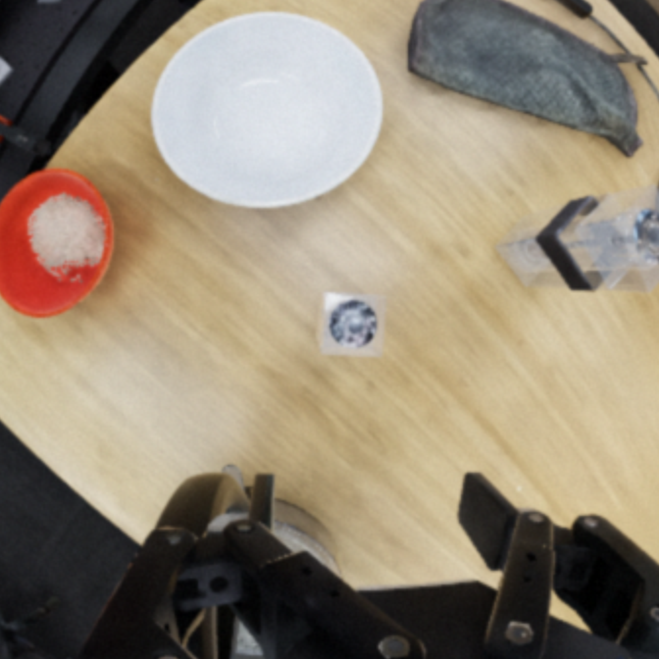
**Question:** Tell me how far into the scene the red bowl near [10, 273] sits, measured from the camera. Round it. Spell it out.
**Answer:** Twenty-eight centimetres

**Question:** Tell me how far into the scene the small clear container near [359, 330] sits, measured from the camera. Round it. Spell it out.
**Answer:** Twenty-four centimetres

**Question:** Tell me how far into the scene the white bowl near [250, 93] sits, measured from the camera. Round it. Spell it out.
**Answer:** Thirty-one centimetres

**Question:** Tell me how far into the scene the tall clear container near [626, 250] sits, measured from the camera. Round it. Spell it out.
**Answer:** Nineteen centimetres

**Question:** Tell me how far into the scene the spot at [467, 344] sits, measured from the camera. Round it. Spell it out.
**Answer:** Thirty-four centimetres

